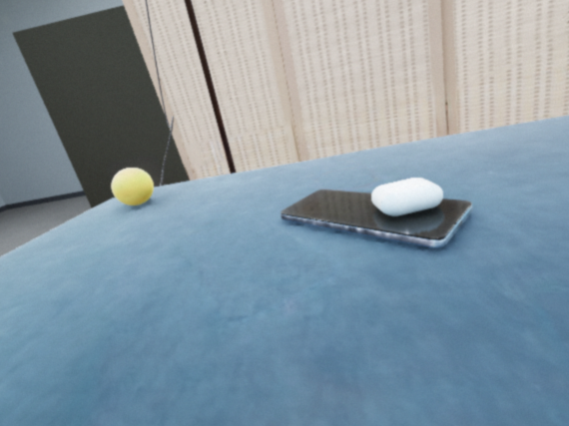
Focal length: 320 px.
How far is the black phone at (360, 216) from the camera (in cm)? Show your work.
Physical span ≈ 16.5 cm
Endpoints: (281, 210), (460, 224)
Apparent span = √((460 − 281)² + (224 − 210)²) = 180 px
Depth = focal length × physical span ÷ apparent span = 320 × 16.5 ÷ 180 = 29.3 cm
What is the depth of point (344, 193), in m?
0.345
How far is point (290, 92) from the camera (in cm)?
108.8
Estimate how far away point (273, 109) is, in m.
1.135
